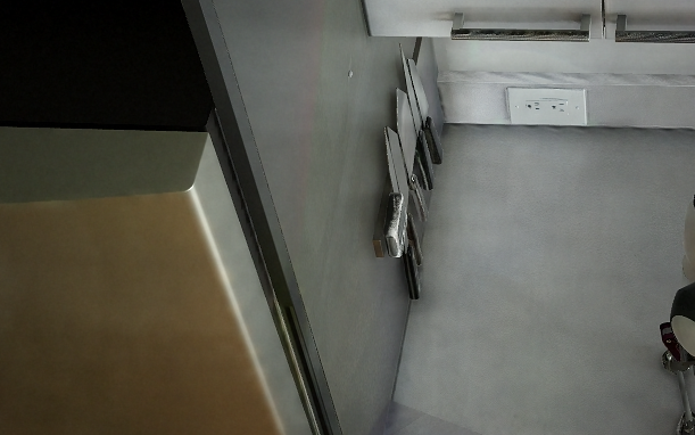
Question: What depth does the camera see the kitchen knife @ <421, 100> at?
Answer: about 231 centimeters

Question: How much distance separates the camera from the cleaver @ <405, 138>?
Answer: about 220 centimeters

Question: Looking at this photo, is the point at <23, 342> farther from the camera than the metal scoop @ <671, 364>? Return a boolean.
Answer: false

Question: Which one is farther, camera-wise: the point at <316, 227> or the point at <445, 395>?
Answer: the point at <445, 395>

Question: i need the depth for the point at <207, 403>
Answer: about 169 centimeters

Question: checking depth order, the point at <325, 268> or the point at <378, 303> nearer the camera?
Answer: the point at <325, 268>

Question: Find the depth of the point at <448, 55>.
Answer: about 247 centimeters

